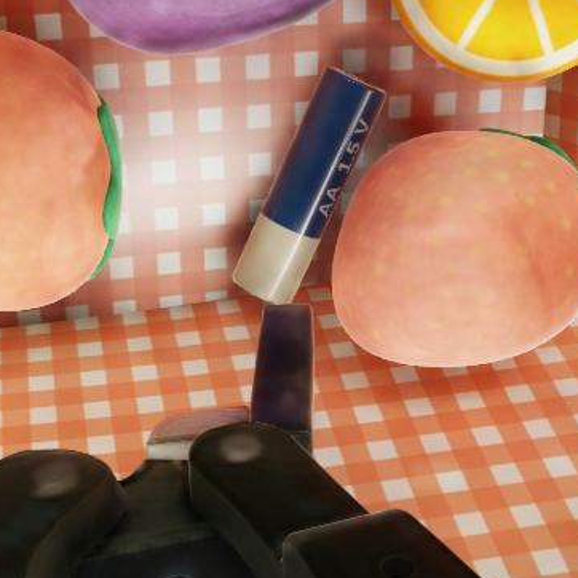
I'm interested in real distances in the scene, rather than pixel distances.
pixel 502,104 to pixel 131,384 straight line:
10 centimetres
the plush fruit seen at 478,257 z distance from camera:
20 centimetres
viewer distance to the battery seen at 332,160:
24 centimetres
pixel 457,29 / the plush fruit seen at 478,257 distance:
5 centimetres
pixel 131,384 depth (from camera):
24 centimetres
